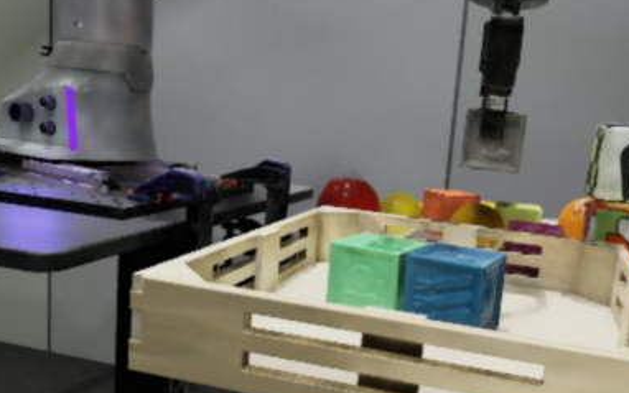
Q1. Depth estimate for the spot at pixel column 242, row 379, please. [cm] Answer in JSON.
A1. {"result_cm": 32.1}

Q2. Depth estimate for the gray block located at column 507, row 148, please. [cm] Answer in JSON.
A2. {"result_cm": 55.1}

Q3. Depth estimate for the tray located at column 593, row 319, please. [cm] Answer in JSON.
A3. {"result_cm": 46.3}

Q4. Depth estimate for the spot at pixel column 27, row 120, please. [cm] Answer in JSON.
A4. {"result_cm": 80.5}

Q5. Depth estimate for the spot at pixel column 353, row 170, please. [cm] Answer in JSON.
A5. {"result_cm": 172.4}

